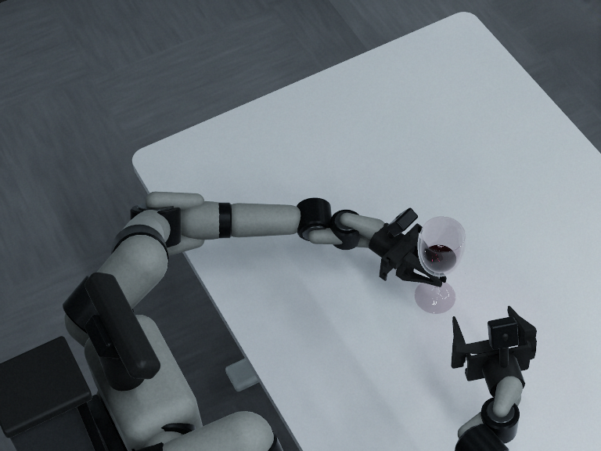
Q: Estimate depth: the wine glass @ x=440, y=243.
A: 2.13 m
Q: Estimate depth: the point at x=10, y=164.
A: 3.55 m
Q: Estimate depth: the point at x=60, y=306.
A: 3.25 m
Q: Estimate depth: the point at x=472, y=121.
A: 2.53 m
Q: Estimate depth: the point at x=205, y=435.
A: 1.73 m
